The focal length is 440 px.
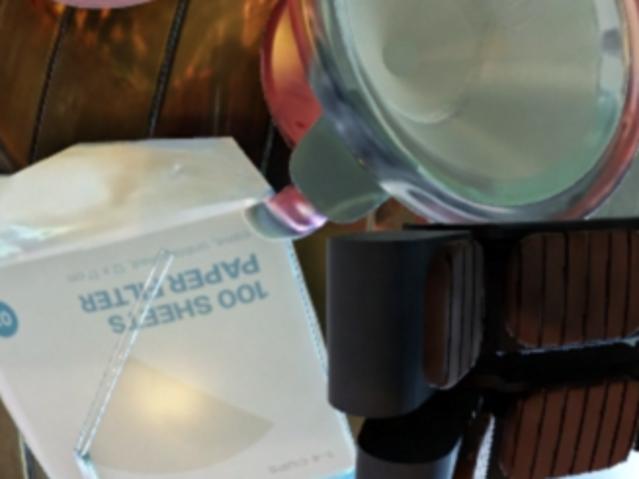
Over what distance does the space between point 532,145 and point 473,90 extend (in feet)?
0.12

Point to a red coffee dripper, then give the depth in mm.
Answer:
(301, 38), 79 mm

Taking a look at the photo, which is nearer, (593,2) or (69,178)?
(593,2)

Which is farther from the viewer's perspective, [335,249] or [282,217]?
[282,217]

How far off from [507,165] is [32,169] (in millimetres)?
162

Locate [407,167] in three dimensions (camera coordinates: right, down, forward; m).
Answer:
(0.019, -0.015, 0.092)

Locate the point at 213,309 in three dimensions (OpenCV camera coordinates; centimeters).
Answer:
(-3.7, 2.5, 15.0)

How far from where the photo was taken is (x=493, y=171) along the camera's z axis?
106mm

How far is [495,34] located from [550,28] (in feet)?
0.07

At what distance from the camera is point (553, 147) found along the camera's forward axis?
0.11 metres

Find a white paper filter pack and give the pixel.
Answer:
(100, 225)

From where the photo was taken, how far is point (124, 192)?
144mm

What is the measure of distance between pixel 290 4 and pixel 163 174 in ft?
0.29

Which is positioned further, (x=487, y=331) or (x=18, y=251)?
(x=18, y=251)

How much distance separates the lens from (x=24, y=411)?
0.14 m

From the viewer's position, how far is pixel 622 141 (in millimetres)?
106

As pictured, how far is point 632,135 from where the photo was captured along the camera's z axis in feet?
0.34

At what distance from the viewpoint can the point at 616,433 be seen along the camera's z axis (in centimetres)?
5.8

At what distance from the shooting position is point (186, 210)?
0.14 m
